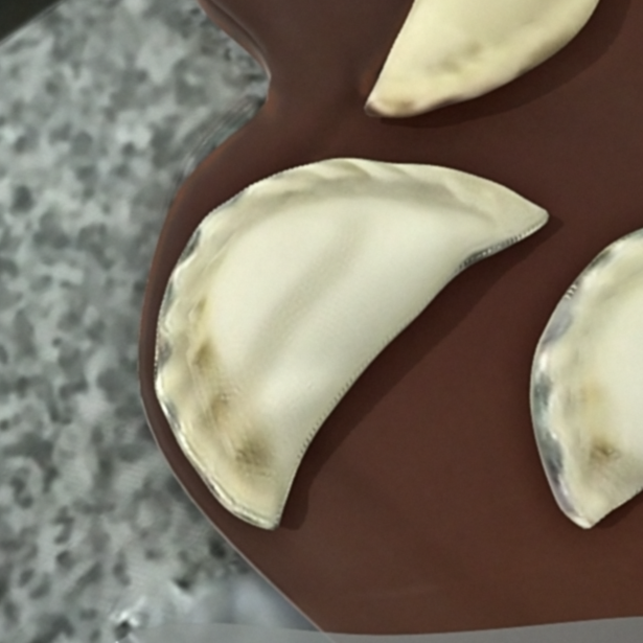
the uncooked empanada near <262, 296> range from camera: 188 millimeters.
lens-to-surface at <312, 455> distance: 207 millimeters.
the surface at <534, 596> z-depth: 202 millimeters.
depth at the surface at <220, 453>: 195 millimeters.
the uncooked empanada near <262, 296> to the surface at <229, 435> straight line: 32 millimeters.
depth of the surface at <591, 433>: 197 millimeters.
